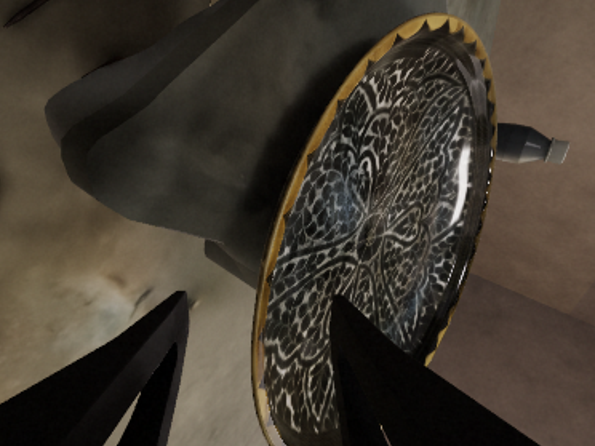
Input: what is distance of point [525, 53] to the camera
In cm, please.
Output: 127.5
Input: I'd like the distance from the camera to the small dark bottle located at [520, 147]. In cm, please.
Output: 44.6
Input: Which one is farther, camera-wise: point [99, 221] or point [509, 103]?
Output: point [509, 103]
Input: Point [203, 437]: less than 40 centimetres from camera?
Output: No
Input: What's the range from the camera to point [578, 197]? In cm, please.
Output: 155.8
